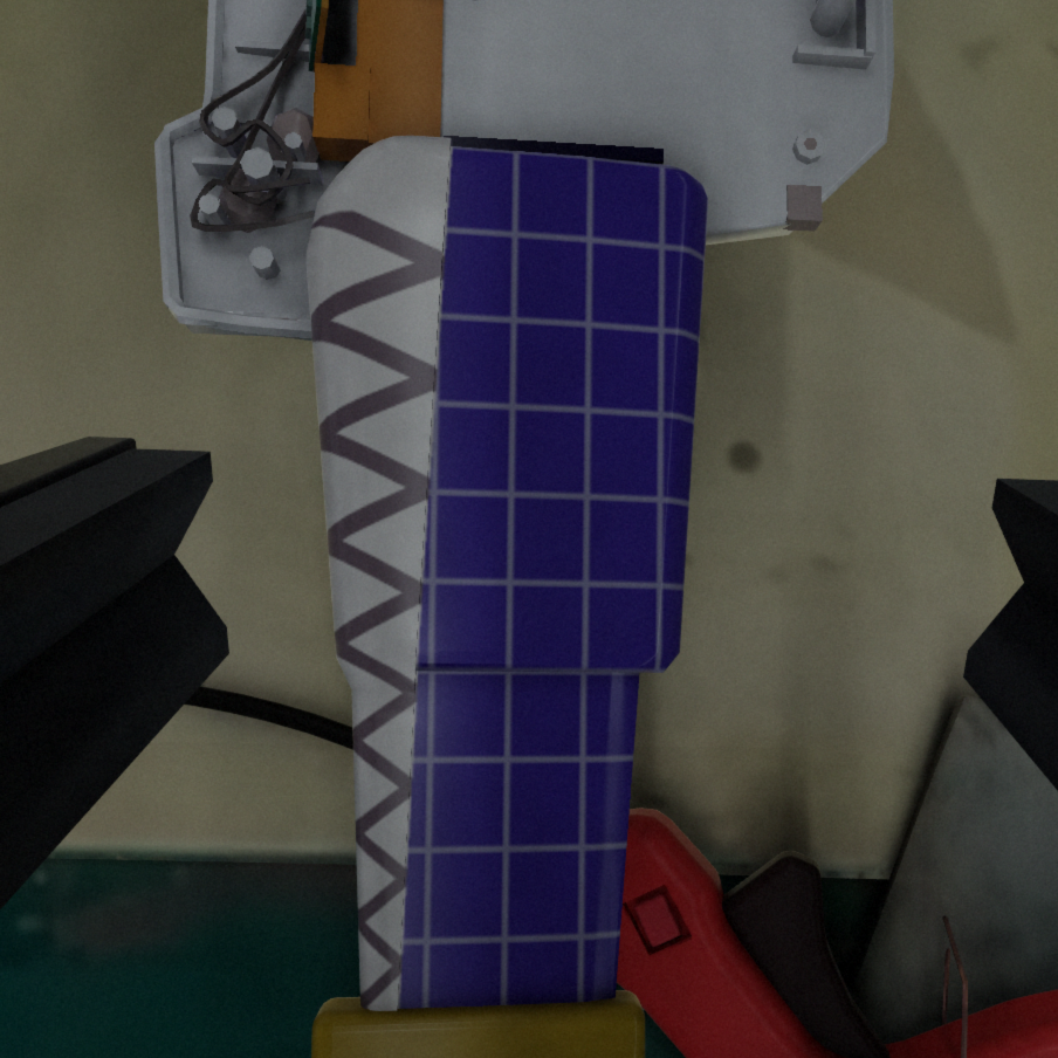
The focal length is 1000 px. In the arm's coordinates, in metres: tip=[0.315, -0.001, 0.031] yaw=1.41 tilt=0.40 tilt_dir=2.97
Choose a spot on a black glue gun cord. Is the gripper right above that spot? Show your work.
Black glue gun cord: at (294, 722)
Spot straight below the gripper: (598, 548)
Gap right in the picture ≈ -0.071 m
Gap up in the picture ≈ -0.033 m
Picture right, in the arm's axes = (cos(yaw), sin(yaw)) = (cos(1.41), sin(1.41)) = (0.160, 0.987)
Picture up, in the arm's axes = (-sin(yaw), cos(yaw)) = (-0.987, 0.160)
Move = gap right × picture right + gap up × picture up = -0.071 × (0.160, 0.987) + (-0.033) × (-0.987, 0.160) = (0.021, -0.075) m
Goal = tip + move = (0.315, -0.001) + (0.021, -0.075) = (0.336, -0.076) m
Distance to move = √(0.021² + (-0.075)²) = 0.078 m
Lined up (within 0.02 m)? 0.078 ≥ 0.02, so no
